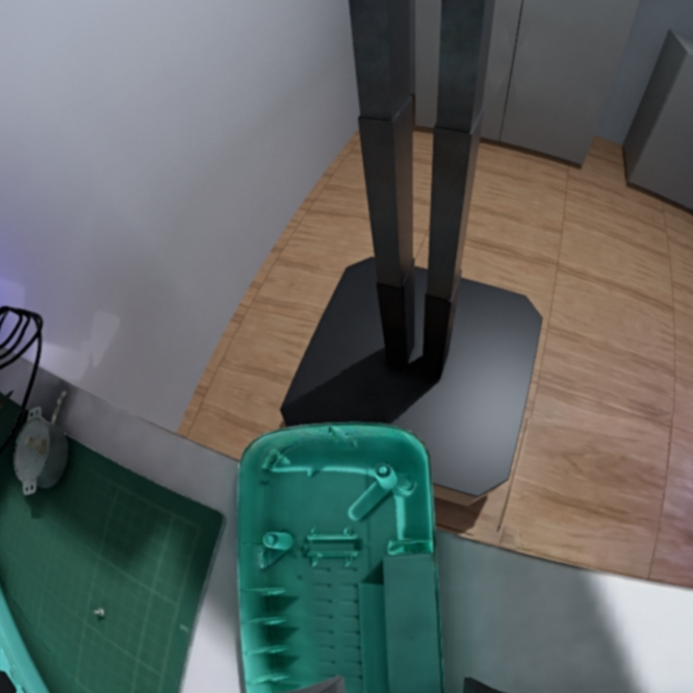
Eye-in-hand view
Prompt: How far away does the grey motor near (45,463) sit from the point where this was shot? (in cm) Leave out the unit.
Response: 22.2

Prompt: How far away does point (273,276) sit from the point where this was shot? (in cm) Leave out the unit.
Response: 159.7

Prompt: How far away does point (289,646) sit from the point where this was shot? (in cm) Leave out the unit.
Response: 16.8

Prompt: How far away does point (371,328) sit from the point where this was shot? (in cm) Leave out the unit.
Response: 110.8

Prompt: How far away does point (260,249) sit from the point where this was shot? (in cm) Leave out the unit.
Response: 159.4

